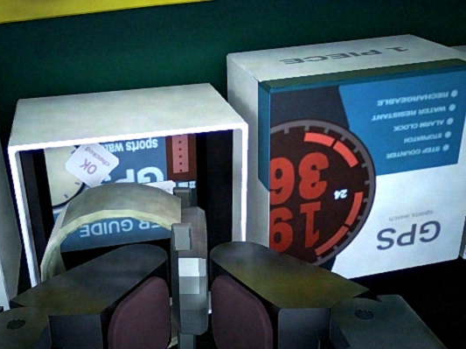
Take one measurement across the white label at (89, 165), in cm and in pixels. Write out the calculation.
Actual span: about 2.0 cm
Opposite edges: (79, 179), (104, 147)
Span in pixels = sqrt((104 - 79)^2 + (179 - 147)^2) = 41 px
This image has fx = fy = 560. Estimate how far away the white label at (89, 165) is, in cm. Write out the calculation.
Distance from the camera = focal length * actual span / span in pixels = 560 * 2.0 / 41 = 27.3 cm
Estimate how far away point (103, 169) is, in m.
0.281
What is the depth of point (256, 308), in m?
0.162
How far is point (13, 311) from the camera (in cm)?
15.6
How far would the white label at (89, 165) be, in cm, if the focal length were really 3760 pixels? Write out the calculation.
Distance from the camera = focal length * actual span / span in pixels = 3760 * 2.0 / 41 = 183.4 cm
